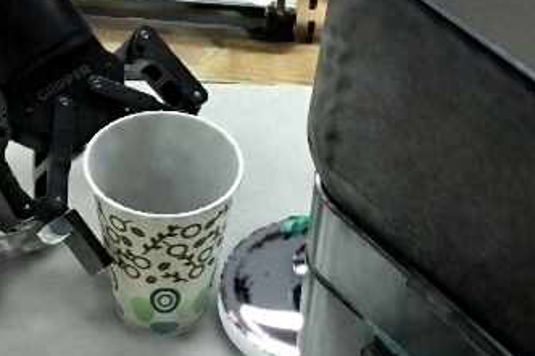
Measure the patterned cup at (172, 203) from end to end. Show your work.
Actual span ≈ 12.8 cm
Opposite edges: (149, 111), (201, 318)
Span in pixels = √((201 - 149)² + (318 - 111)²) = 213 px
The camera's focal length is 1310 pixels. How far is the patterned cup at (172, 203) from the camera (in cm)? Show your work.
Depth = focal length · actual span / span in pixels = 1310 · 12.8 / 213 = 78.7 cm
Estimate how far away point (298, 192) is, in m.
0.882
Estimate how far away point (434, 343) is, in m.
0.548
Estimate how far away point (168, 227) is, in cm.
70.1
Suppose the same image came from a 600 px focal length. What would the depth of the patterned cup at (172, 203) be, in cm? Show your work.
Depth = focal length · actual span / span in pixels = 600 · 12.8 / 213 = 36.1 cm
